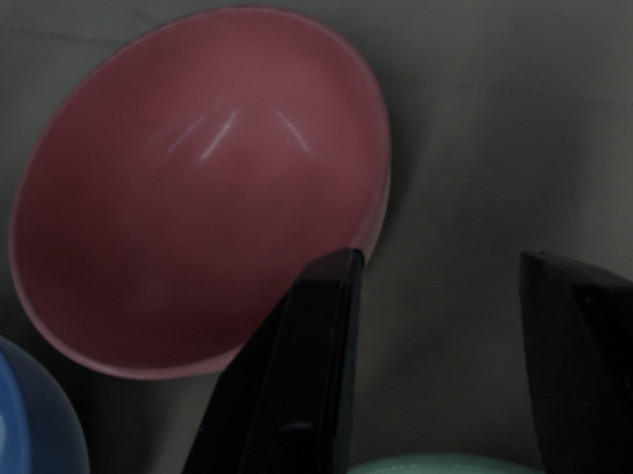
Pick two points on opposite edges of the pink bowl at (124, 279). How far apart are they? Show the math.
True size: about 13.3 cm
Opposite edges: (27, 314), (367, 64)
Apparent size = sqrt((367 - 27)^2 + (314 - 64)^2) = 422 px
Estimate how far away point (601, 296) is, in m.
0.068
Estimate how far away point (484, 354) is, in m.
0.182
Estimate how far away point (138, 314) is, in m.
0.197
